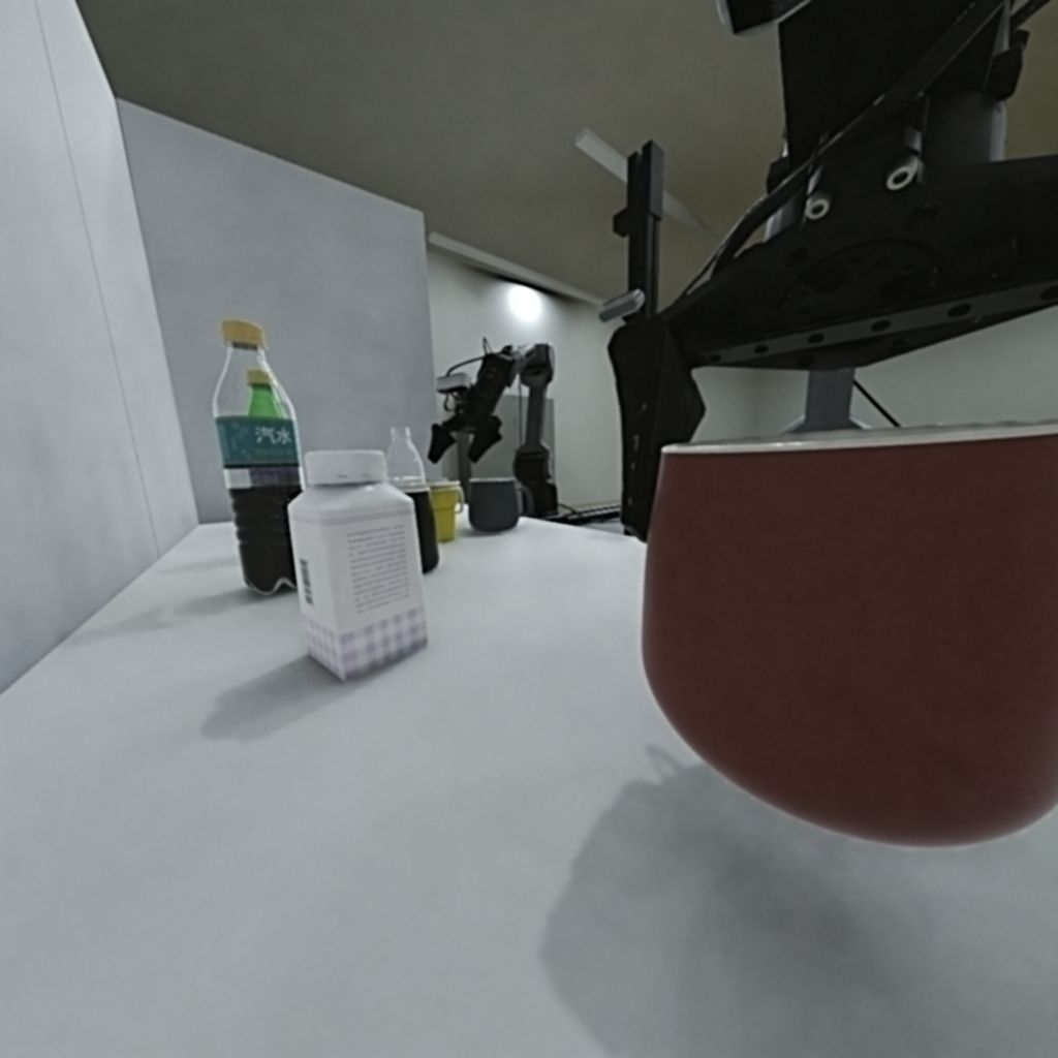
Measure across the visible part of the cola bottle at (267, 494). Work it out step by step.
Actual size ≈ 21.6 cm
Opposite edges: (240, 341), (284, 582)
Apparent size = √((284 - 240)² + (582 - 341)²) = 245 px
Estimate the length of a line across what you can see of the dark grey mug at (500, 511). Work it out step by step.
Actual size ≈ 8.9 cm
Opposite edges: (500, 478), (500, 532)
Apparent size = 532 - 478 = 54 px
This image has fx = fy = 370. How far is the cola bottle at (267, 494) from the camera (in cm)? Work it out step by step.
Depth = focal length × actual size / apparent size = 370 × 21.6 / 245 = 32.6 cm
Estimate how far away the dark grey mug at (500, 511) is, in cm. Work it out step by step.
Depth = focal length × actual size / apparent size = 370 × 8.9 / 54 = 61.0 cm
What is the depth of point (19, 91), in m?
0.33
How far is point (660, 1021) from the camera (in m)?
0.08
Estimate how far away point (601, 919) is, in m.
0.09
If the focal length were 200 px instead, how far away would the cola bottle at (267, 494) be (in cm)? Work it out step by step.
Depth = focal length × actual size / apparent size = 200 × 21.6 / 245 = 17.6 cm
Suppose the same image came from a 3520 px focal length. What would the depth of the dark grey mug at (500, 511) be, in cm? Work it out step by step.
Depth = focal length × actual size / apparent size = 3520 × 8.9 / 54 = 580.1 cm
